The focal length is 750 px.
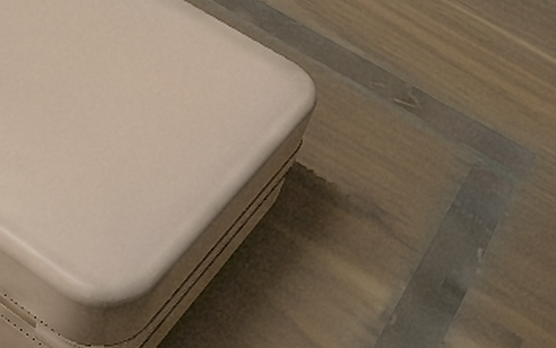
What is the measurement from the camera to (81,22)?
7.79 inches

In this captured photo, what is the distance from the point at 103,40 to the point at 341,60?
0.413ft

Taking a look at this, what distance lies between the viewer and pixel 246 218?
0.657 feet

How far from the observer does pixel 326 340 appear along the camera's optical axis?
0.209 m

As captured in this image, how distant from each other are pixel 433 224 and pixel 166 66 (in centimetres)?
10.8

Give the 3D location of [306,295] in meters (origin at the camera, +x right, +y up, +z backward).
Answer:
(0.008, -0.034, -0.217)

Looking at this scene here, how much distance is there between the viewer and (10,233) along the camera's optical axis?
14.9cm

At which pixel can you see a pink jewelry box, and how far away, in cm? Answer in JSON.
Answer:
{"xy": [139, 139], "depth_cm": 17.5}

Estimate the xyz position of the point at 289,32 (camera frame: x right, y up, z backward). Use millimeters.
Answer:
(4, 58, -302)

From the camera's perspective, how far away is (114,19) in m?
0.203

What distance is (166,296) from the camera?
167 millimetres

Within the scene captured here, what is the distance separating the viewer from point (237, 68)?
203 mm

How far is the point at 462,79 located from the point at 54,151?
0.197 metres

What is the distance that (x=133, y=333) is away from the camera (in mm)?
160
